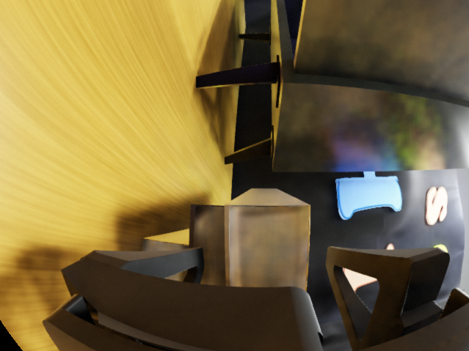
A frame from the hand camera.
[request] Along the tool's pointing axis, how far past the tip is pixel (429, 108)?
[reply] It's 5.7 in.
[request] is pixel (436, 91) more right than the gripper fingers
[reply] yep
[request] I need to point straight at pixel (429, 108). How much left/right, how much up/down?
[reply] Jog 10.5 in right and 5.3 in up.
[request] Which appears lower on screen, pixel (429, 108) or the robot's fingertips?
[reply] The robot's fingertips are lower in the frame.
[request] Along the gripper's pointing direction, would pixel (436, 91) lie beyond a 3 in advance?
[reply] yep
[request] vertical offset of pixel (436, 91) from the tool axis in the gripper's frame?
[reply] Looks like 6.5 in up.
